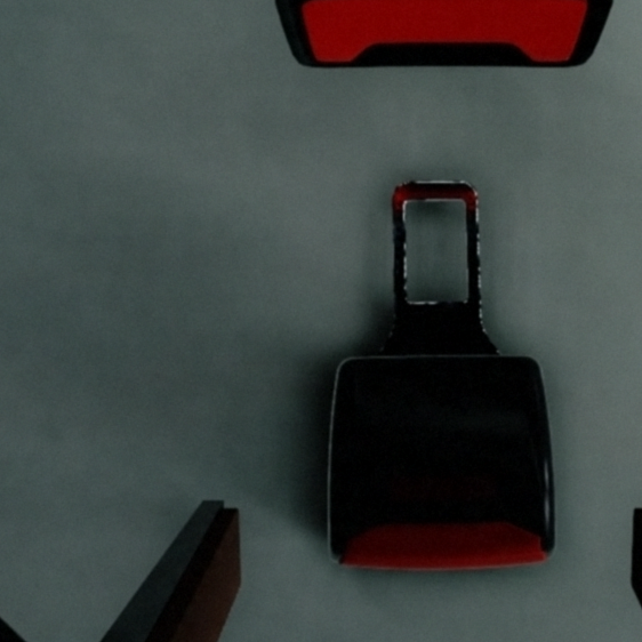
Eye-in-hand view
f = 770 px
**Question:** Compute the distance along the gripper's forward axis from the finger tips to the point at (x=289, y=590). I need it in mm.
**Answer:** 40 millimetres.

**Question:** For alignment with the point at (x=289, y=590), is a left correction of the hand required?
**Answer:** yes

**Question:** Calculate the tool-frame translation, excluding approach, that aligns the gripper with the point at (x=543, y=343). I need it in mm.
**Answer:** You'd move 27 millimetres to the right and 22 millimetres up.

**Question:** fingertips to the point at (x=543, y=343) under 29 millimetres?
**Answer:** no

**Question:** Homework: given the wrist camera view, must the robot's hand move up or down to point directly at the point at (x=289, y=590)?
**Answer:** Down, in the camera frame.

